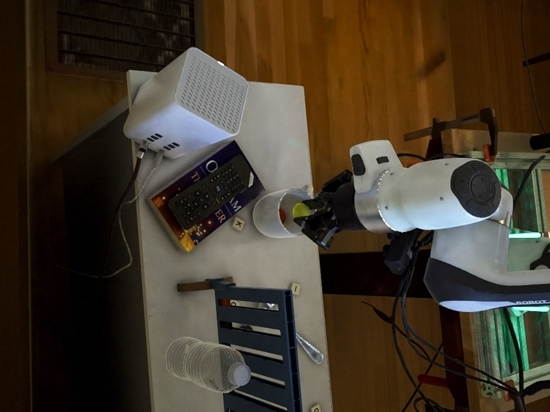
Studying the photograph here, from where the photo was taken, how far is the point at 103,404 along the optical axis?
1145 mm

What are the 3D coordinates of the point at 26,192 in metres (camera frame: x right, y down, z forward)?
(-0.615, -0.033, 1.399)

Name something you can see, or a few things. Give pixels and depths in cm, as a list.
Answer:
- water bottle [205,373]: 79.2 cm
- black remote [198,195]: 91.0 cm
- white box speaker [167,109]: 75.6 cm
- metal utensil [317,358]: 107.4 cm

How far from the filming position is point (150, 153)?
93.0 centimetres

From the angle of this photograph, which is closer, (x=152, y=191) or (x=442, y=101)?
(x=152, y=191)

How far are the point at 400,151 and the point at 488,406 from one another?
1.157m

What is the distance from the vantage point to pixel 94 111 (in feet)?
4.961

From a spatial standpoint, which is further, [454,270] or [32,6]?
[32,6]

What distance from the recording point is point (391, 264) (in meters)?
0.818

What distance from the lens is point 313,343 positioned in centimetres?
107.7

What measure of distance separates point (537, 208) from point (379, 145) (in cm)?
65.8

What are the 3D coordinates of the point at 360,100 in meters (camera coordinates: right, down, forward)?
(0.309, -0.382, 2.054)

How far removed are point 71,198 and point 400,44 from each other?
145.6 centimetres

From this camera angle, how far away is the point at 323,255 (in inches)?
62.83

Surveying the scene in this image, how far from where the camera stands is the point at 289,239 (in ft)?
3.506

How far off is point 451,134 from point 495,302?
1.870ft

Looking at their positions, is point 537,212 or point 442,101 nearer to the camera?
point 537,212

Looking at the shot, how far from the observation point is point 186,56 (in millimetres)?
765
